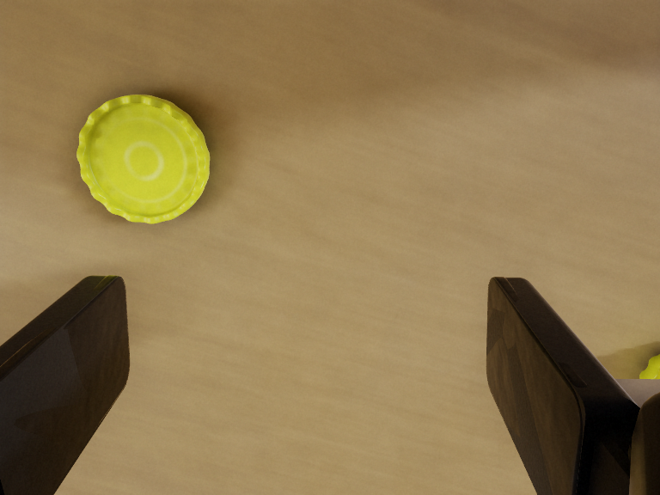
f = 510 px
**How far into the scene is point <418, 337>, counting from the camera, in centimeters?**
approx. 14.8 cm

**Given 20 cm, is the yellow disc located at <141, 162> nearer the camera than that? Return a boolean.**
true

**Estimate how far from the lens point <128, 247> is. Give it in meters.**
approx. 0.140 m

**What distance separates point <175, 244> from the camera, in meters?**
approx. 0.140 m

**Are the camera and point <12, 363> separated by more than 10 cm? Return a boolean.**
false

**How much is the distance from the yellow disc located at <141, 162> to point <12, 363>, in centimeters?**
approx. 7.7 cm

